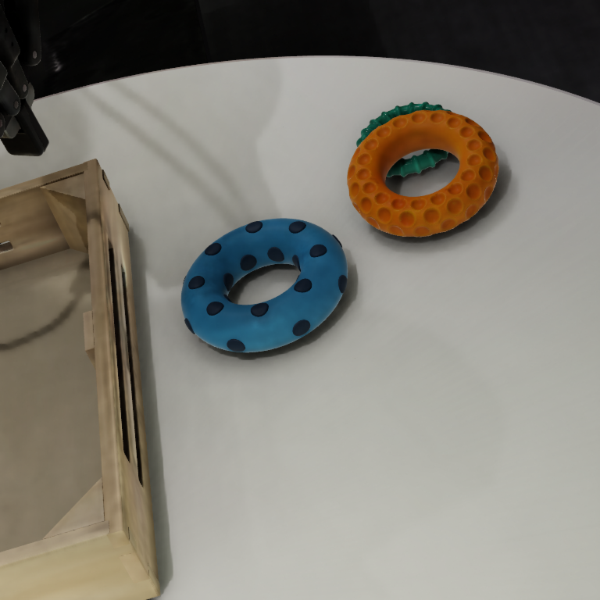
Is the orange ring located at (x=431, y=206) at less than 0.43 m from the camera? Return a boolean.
False
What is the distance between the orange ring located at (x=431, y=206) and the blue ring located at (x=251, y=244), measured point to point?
About 0.106 m
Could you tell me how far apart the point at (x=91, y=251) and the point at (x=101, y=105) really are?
About 0.232 m
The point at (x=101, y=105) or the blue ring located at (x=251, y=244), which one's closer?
The blue ring located at (x=251, y=244)
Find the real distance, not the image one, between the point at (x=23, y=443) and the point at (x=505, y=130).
About 0.341 m
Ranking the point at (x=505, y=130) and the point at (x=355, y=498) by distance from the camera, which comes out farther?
The point at (x=505, y=130)
